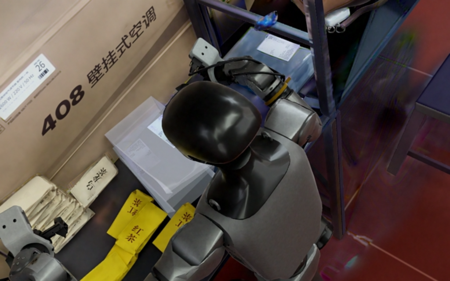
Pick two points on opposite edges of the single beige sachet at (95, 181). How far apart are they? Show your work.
True size ≈ 5.9 cm
Edges: (85, 172), (103, 188)
Apparent size = √((103 - 85)² + (188 - 172)²) = 24 px
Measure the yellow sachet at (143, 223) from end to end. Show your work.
True size ≈ 12.2 cm
Edges: (124, 249), (157, 206)
Apparent size = √((157 - 124)² + (249 - 206)²) = 54 px
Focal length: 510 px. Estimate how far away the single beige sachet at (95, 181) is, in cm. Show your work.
Depth = focal length · true size / apparent size = 510 · 5.9 / 24 = 125.4 cm
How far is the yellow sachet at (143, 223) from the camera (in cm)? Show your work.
Depth = focal length · true size / apparent size = 510 · 12.2 / 54 = 115.2 cm
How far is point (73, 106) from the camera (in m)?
1.123
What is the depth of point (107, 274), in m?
1.129
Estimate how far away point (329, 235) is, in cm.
121.0
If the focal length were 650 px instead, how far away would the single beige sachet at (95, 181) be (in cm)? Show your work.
Depth = focal length · true size / apparent size = 650 · 5.9 / 24 = 159.8 cm
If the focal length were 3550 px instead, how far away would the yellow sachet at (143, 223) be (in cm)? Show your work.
Depth = focal length · true size / apparent size = 3550 · 12.2 / 54 = 802.0 cm
